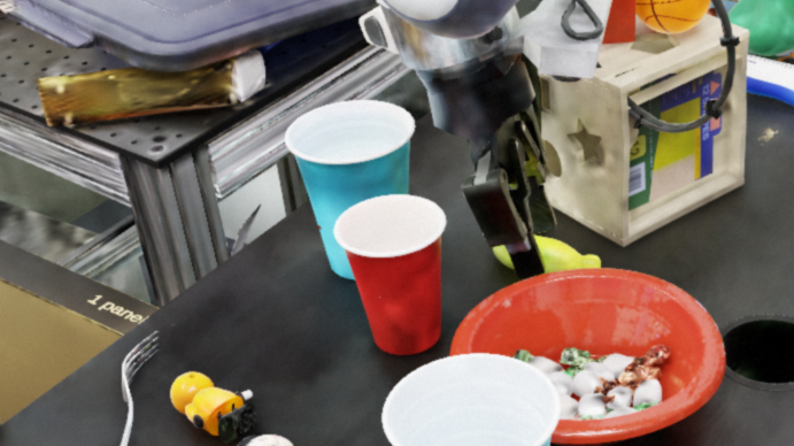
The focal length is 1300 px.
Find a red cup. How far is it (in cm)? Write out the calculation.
Pixel: (383, 268)
Edges: (390, 195), (390, 354)
Apparent size = 354 - 195 = 159 px
Real size: about 11.3 cm
Distance = focal length * real size / apparent size = 1300 * 11.3 / 159 = 92.4 cm
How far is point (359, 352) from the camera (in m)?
0.940
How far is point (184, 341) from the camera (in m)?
0.963
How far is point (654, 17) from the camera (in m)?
1.000
